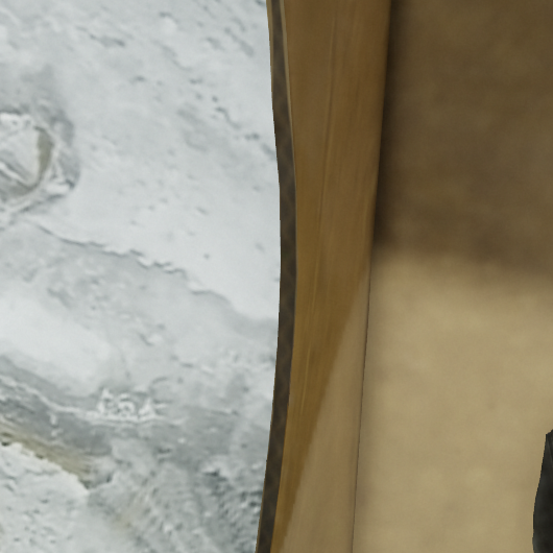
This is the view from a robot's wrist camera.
Q: I want to know how far the surface at (120, 493) is from the camera. Tell me briefly.
A: Somewhere near 241 mm.
Q: i need the depth for the surface at (91, 364)
Tell me briefly.
A: Roughly 241 mm.
Q: Of the two, the surface at (523, 406) and the surface at (78, 362), which is closest to the camera? Tell me briefly.
A: the surface at (523, 406)
Q: Checking: how far is the surface at (386, 0) from the surface at (120, 493)? Tell me briefly.
A: approx 141 mm
Q: What's the distance between the surface at (78, 362) and the surface at (91, 364)? Tell me briefly.
A: Roughly 3 mm in a straight line.
Q: Let me know whether the surface at (188, 2) is farther from the camera than 100 mm.
A: Yes
Q: Where along the depth axis is the surface at (407, 486), counting from the camera? Tell me briefly.
A: 157 mm, roughly.
